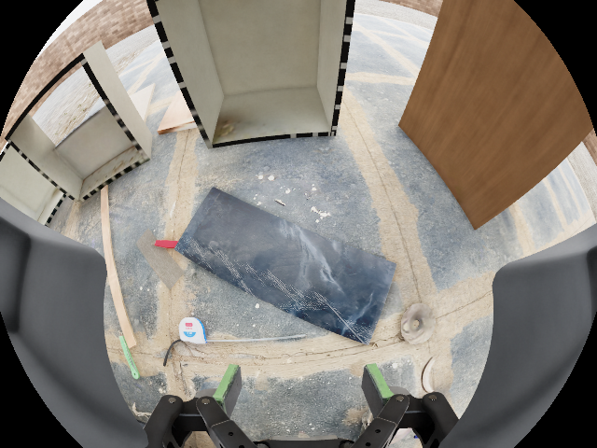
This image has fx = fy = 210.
At what distance from the camera does the open cabinet carcass at (x=81, y=156) appear? Use a full sentence. -> The z-distance from the camera to the open cabinet carcass at (x=81, y=156) is 54cm.
Quick one: depth of the light wooden strip at (x=125, y=323)? Use a full sentence. -> The estimated depth of the light wooden strip at (x=125, y=323) from the camera is 40cm.
the depth at the disc at (x=427, y=324)? Tell me briefly. -> The depth of the disc at (x=427, y=324) is 41cm.
Depth of the grey brown laminate strip at (x=165, y=273) from the viewer? Use a full sentence. -> The photo places the grey brown laminate strip at (x=165, y=273) at a depth of 47cm.
Q: distance between the grey brown laminate strip at (x=165, y=273) and the dark rectangular panel at (x=242, y=254)? Use a full sentence. -> The real-world distance between the grey brown laminate strip at (x=165, y=273) and the dark rectangular panel at (x=242, y=254) is approximately 22cm.
Do you think the spot at (x=297, y=112) or the dark rectangular panel at (x=242, y=254) is closer to the camera? Use a full sentence. -> Depth-wise, of the spot at (x=297, y=112) and the dark rectangular panel at (x=242, y=254), the nearer is the dark rectangular panel at (x=242, y=254).
